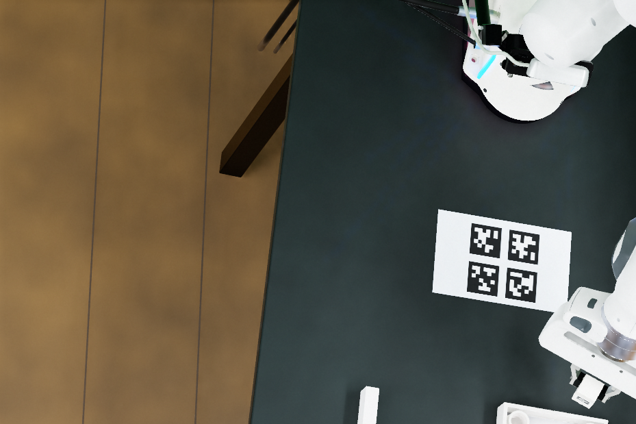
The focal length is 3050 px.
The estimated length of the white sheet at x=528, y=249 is 0.21 metres.
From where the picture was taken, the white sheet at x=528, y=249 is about 4.57 metres away.
